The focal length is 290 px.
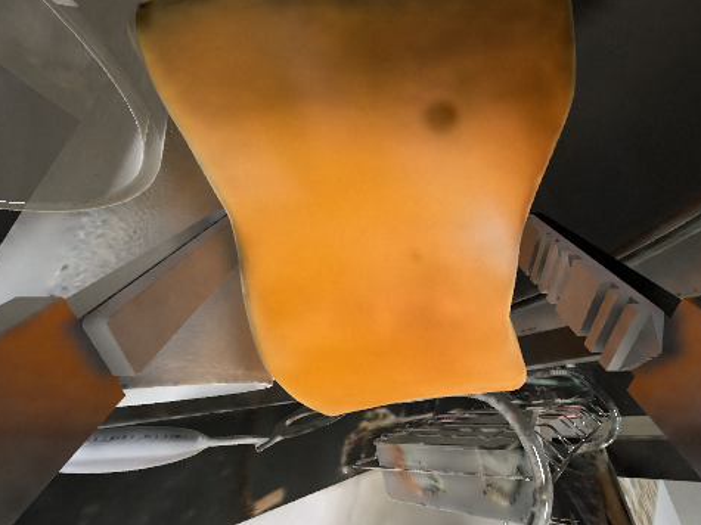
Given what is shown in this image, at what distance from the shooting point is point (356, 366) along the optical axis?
81mm

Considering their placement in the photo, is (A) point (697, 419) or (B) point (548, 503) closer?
(A) point (697, 419)

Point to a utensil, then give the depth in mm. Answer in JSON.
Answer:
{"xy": [177, 446], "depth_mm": 236}

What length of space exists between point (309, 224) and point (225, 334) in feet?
0.149

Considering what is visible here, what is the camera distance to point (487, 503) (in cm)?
23.8

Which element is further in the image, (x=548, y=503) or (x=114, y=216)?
(x=548, y=503)

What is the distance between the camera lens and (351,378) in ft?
0.274

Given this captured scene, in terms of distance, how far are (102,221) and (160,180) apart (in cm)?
2.0

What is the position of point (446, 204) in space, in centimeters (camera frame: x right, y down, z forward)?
(2.1, -1.2, 5.9)

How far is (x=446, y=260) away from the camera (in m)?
0.066

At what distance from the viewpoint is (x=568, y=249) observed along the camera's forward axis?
0.053 m

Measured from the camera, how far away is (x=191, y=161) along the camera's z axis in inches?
4.25

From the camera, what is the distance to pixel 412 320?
0.072 meters

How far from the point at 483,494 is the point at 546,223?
0.287 m

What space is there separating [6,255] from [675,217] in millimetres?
159

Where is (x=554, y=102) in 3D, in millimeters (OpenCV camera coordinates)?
(36, -28, 45)

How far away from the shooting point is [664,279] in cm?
11.2
